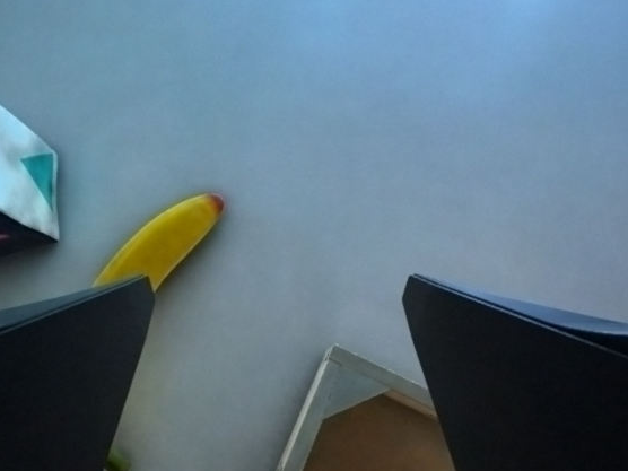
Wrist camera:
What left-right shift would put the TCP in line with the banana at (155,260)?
That's 79 mm left.
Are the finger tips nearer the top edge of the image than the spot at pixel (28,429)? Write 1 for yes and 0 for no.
1.
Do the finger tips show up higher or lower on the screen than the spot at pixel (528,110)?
The finger tips are lower in the image.
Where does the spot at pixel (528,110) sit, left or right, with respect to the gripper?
Looks like right.
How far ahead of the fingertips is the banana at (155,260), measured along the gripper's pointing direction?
Approximately 110 mm.
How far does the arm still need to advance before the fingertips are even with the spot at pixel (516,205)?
About 171 mm along the axis.
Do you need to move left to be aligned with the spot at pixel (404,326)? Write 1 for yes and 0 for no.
0
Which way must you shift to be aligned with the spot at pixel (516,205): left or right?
For the spot at pixel (516,205), it's right.
